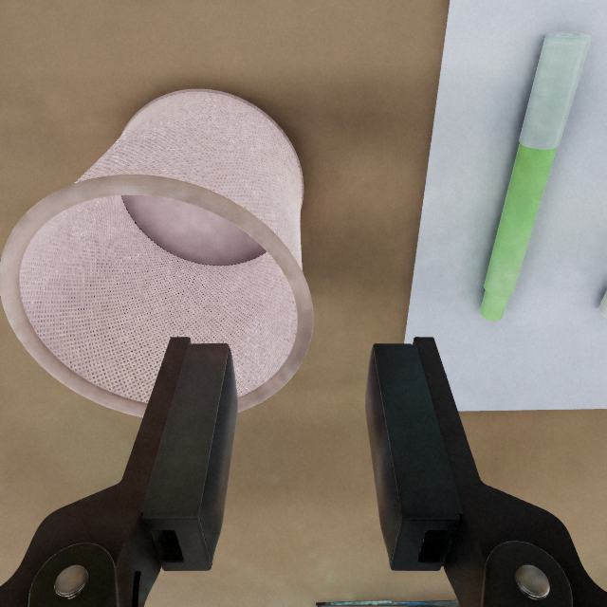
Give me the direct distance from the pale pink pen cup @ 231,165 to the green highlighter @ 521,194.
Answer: About 12.8 cm
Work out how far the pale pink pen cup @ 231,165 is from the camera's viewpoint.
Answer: About 14.2 cm
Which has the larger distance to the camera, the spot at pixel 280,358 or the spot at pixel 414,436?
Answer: The spot at pixel 280,358
